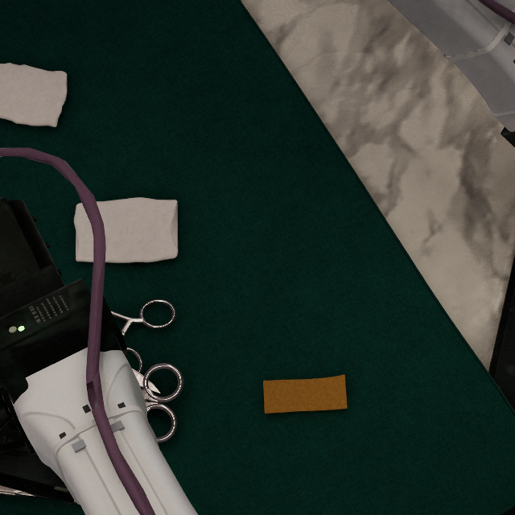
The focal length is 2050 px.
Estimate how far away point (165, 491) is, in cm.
99.6
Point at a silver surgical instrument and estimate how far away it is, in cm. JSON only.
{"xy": [148, 397], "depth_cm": 140.8}
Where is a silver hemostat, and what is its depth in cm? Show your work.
Position in the image: (130, 320)
Edges: (125, 322), (175, 309)
Apparent size = √((175 − 125)² + (322 − 309)²) = 52 px
True size ≈ 3.6 cm
Distance from the camera = focal length × true size ÷ apparent size = 2050 × 3.6 ÷ 52 = 141.9 cm
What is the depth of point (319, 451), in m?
1.401
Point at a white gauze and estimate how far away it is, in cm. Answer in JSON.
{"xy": [29, 90], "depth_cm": 152.3}
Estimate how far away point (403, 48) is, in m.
1.531
